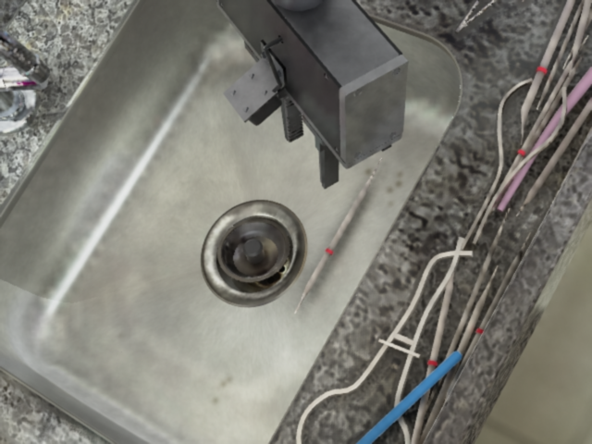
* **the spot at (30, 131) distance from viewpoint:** 852 mm
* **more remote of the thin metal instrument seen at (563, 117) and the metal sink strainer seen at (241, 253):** the metal sink strainer
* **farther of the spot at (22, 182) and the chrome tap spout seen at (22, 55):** the spot at (22, 182)
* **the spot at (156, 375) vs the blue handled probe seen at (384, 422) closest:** the blue handled probe seen at (384, 422)
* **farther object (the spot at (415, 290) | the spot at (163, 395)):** the spot at (163, 395)
